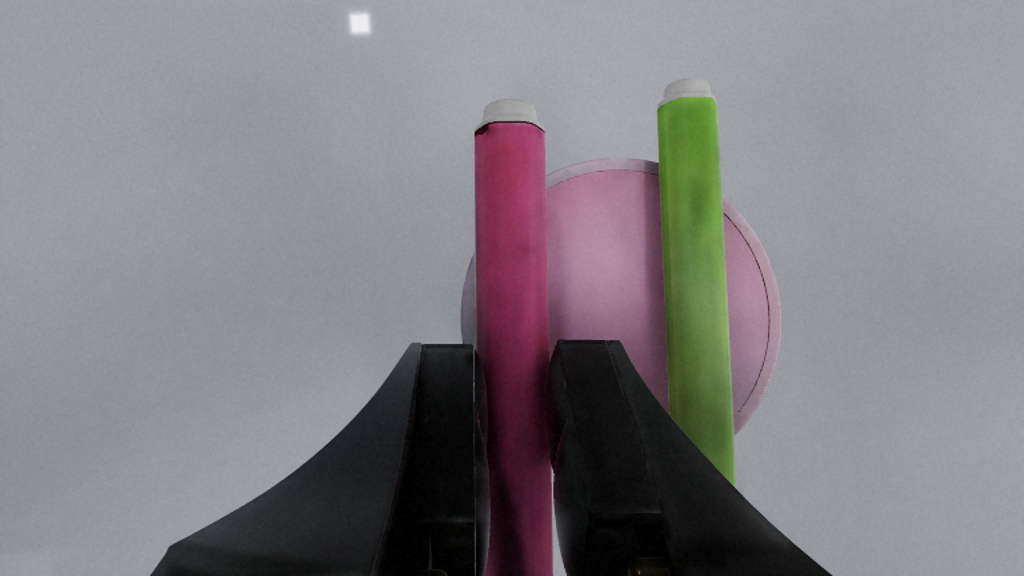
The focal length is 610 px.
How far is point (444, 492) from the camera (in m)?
0.08
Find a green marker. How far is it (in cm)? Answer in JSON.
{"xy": [694, 330], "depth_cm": 13.7}
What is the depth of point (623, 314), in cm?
15.1
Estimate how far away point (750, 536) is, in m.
0.07
